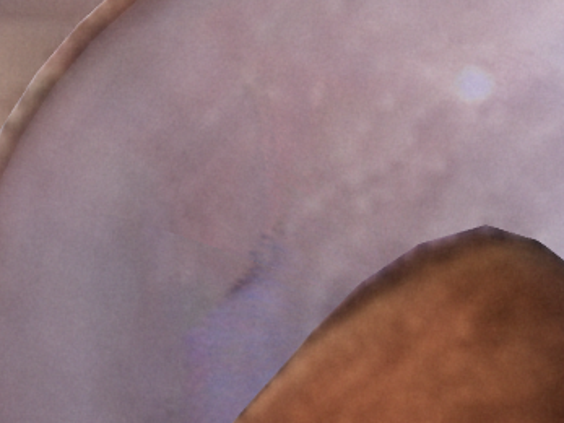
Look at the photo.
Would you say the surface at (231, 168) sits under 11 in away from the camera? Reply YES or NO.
YES
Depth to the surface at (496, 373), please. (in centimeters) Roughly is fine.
8 cm
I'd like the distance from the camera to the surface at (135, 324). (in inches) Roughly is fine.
6 in
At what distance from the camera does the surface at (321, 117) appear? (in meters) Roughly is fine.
0.17 m
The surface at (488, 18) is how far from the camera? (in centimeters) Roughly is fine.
15 cm
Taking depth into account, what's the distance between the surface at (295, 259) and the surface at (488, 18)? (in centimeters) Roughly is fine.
6 cm
